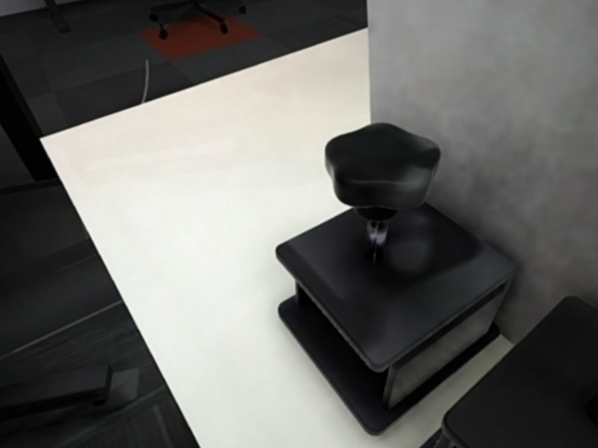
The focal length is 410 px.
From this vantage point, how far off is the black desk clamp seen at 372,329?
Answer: 16.8 centimetres.
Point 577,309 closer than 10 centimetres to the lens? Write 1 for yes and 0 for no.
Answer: 0
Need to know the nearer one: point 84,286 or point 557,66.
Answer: Point 557,66.
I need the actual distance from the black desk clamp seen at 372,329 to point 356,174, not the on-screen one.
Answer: 6.6 centimetres.
